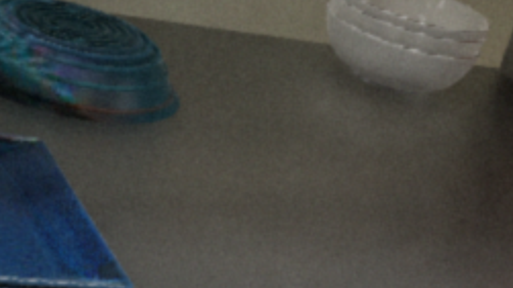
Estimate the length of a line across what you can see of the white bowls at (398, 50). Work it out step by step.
True size: about 13.4 cm
Edges: (327, 27), (465, 73)
Size in the image = sqrt((465 - 327)^2 + (73 - 27)^2) = 145 px
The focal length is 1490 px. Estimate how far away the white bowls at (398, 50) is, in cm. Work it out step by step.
Distance from the camera = focal length * true size / size in the image = 1490 * 13.4 / 145 = 137.7 cm
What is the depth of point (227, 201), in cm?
102.3
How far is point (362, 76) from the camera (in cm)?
139.2
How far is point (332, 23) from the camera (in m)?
1.371
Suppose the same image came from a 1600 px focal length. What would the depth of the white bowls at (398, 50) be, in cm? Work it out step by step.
Distance from the camera = focal length * true size / size in the image = 1600 * 13.4 / 145 = 147.9 cm
